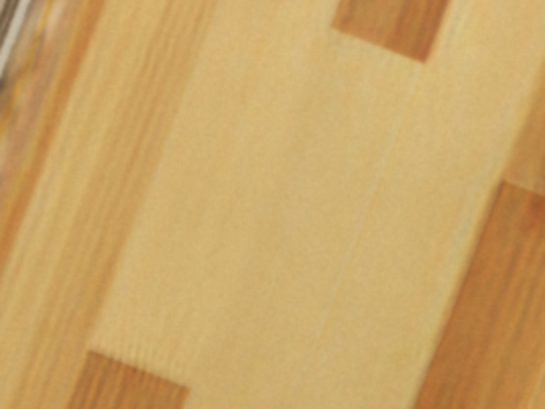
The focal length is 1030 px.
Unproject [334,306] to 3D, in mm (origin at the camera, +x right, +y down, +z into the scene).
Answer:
(17, 28, 286)

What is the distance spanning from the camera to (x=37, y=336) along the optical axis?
0.935ft

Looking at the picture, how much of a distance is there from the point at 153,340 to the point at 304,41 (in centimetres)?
9.3

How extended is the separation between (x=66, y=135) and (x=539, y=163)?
13.2 centimetres

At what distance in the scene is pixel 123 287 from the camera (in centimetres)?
28.6

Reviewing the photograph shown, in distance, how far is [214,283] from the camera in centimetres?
28.6

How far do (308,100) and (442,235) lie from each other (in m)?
0.053

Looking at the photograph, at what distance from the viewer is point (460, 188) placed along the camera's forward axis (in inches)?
11.33

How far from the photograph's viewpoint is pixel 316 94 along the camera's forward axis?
289 millimetres

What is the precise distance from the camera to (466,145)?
0.288 m

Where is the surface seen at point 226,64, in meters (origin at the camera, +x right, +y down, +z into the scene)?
(-0.013, -0.039, 0.290)

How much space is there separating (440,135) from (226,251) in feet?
0.222

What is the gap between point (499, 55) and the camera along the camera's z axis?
0.290m

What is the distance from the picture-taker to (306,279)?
0.938ft

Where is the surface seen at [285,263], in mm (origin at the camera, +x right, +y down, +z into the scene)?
(4, 17, 286)

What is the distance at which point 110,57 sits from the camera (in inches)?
11.42
